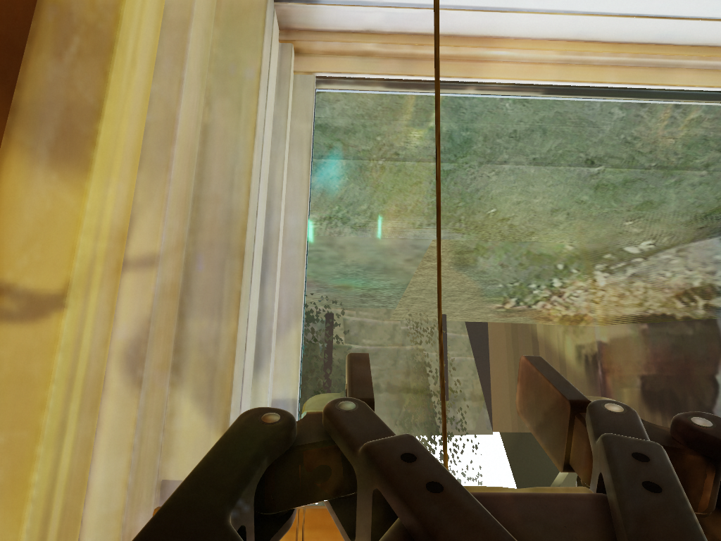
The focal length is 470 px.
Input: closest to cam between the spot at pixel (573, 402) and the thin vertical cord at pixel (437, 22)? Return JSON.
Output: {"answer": "spot at pixel (573, 402)"}
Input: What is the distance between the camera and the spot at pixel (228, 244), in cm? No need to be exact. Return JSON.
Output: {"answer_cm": 25}
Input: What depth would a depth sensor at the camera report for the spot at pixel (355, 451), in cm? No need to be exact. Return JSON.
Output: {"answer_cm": 10}
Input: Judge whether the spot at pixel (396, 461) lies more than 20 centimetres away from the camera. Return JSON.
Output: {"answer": false}
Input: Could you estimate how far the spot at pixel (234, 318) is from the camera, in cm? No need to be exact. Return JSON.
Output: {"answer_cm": 24}
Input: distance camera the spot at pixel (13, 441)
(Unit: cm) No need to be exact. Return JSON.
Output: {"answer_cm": 16}
